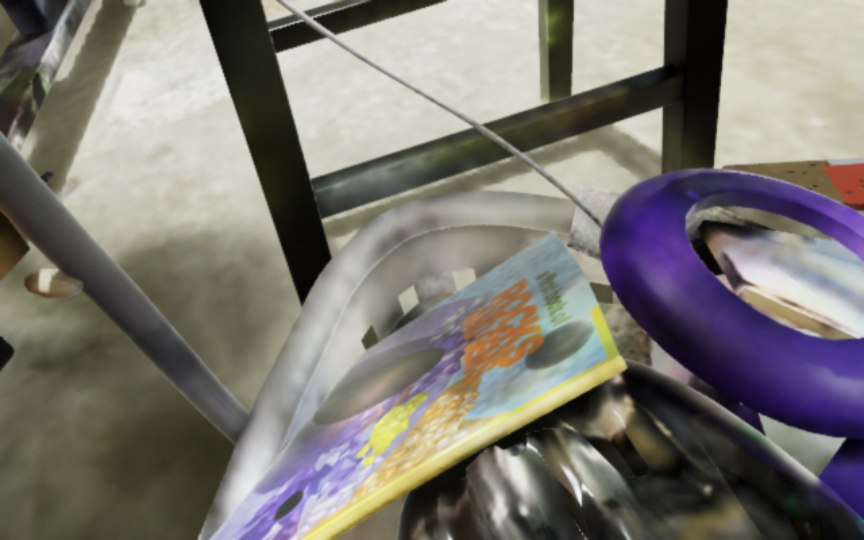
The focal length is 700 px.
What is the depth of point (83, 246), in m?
0.33
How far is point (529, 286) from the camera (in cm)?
42.5
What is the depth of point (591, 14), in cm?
112.9
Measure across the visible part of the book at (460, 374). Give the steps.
Actual span ≈ 23.2 cm
Endpoints: (237, 505), (595, 296)
Span in the image = √((595 − 237)² + (505 − 296)²) = 415 px
